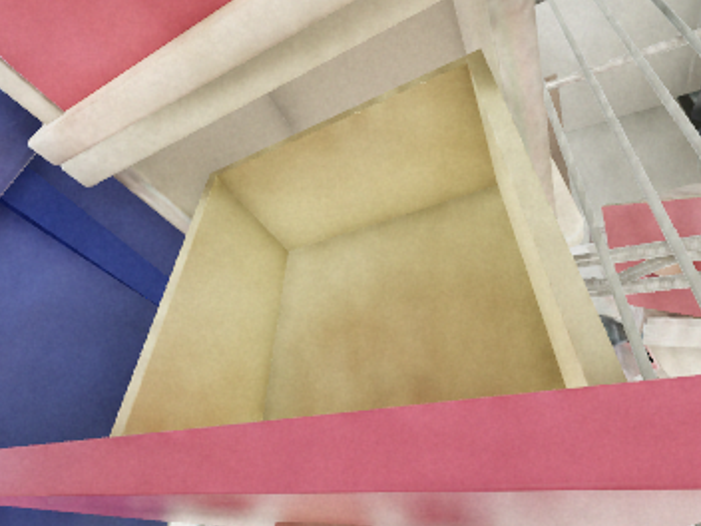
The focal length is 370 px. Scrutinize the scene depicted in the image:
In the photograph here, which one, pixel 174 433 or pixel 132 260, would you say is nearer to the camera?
pixel 174 433

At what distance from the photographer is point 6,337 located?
107mm

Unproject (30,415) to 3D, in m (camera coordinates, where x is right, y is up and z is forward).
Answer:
(-0.098, -0.046, 0.110)

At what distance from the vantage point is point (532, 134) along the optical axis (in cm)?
11.3

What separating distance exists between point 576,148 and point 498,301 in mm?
1133

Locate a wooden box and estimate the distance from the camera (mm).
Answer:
[413,150], 143 mm

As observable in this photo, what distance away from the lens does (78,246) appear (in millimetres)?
130

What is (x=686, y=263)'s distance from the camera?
0.409 ft

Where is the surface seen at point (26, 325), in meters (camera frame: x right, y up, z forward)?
(-0.102, -0.020, 0.113)

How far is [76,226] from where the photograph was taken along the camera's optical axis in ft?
0.429

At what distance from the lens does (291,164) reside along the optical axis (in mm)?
149

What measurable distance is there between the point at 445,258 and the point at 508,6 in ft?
0.276

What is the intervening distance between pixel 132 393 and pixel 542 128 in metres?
0.139

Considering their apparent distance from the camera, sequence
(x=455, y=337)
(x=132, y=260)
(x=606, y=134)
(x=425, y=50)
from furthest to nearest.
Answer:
(x=606, y=134) → (x=425, y=50) → (x=132, y=260) → (x=455, y=337)

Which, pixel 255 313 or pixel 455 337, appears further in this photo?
pixel 255 313

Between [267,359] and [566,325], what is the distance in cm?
12.1

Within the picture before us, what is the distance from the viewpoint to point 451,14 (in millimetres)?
196

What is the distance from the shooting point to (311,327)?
159mm
